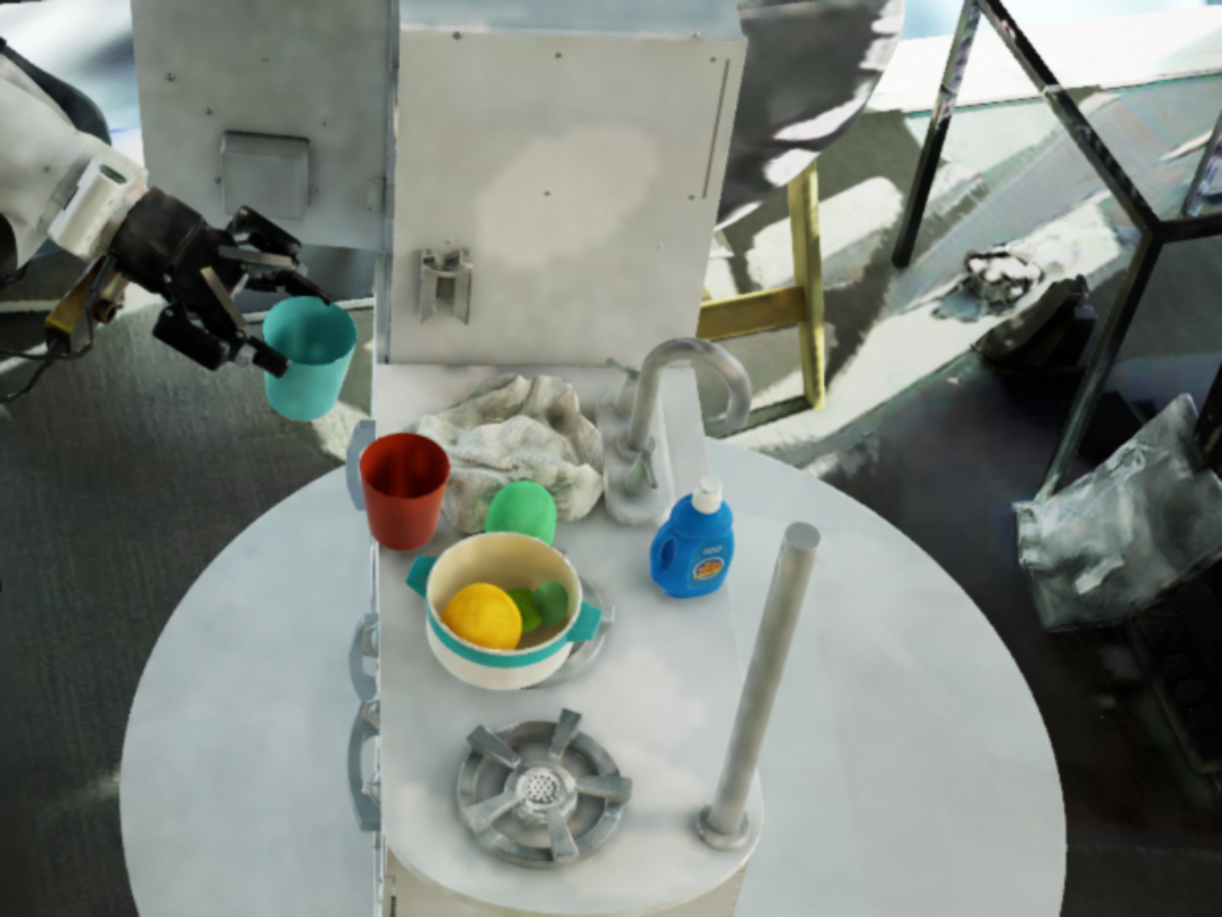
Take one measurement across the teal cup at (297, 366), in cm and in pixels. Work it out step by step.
Physical size ~ 10.0 cm
Edge pixels: (281, 415), (320, 299)
Apparent size = sqrt((320 - 281)**2 + (415 - 299)**2) = 122 px
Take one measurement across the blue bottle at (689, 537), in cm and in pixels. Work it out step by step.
Physical size ~ 6.7 cm
Edge pixels: (654, 537), (733, 537)
Apparent size = 733 - 654 = 79 px
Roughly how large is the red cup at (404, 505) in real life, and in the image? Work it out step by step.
Physical size ~ 10.0 cm
Edge pixels: (404, 433), (404, 550)
Apparent size = 550 - 433 = 117 px
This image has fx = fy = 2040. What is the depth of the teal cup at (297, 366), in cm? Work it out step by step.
Depth = focal length * physical size / apparent size = 2040 * 10.0 / 122 = 167.2 cm
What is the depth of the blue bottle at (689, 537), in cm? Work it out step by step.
Depth = focal length * physical size / apparent size = 2040 * 6.7 / 79 = 173.0 cm
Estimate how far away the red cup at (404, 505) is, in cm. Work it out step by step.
Depth = focal length * physical size / apparent size = 2040 * 10.0 / 117 = 174.4 cm
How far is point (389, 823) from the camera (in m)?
1.57
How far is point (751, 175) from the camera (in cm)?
326.0
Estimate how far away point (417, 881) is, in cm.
165.1
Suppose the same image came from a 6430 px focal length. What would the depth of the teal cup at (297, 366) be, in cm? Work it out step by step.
Depth = focal length * physical size / apparent size = 6430 * 10.0 / 122 = 527.0 cm
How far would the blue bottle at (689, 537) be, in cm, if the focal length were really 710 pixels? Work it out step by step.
Depth = focal length * physical size / apparent size = 710 * 6.7 / 79 = 60.2 cm
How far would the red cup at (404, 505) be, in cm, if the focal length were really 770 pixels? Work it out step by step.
Depth = focal length * physical size / apparent size = 770 * 10.0 / 117 = 65.8 cm
